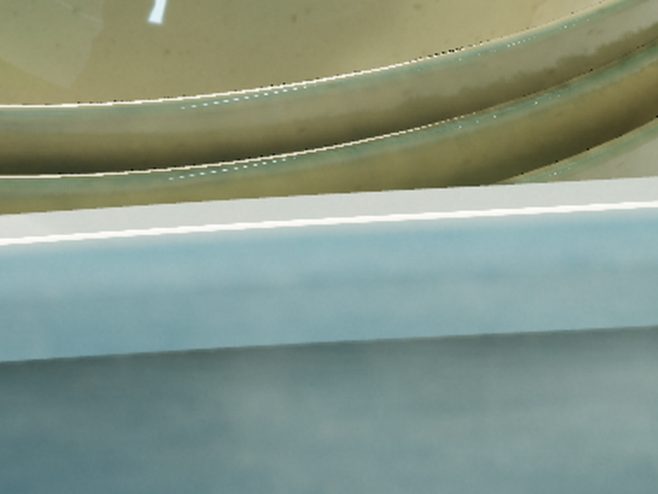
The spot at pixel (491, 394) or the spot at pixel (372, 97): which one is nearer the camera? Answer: The spot at pixel (491, 394).
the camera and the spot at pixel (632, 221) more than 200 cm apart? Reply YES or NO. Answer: NO.
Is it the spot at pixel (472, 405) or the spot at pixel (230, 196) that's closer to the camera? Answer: The spot at pixel (472, 405).
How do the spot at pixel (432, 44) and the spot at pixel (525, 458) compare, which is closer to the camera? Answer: The spot at pixel (525, 458).
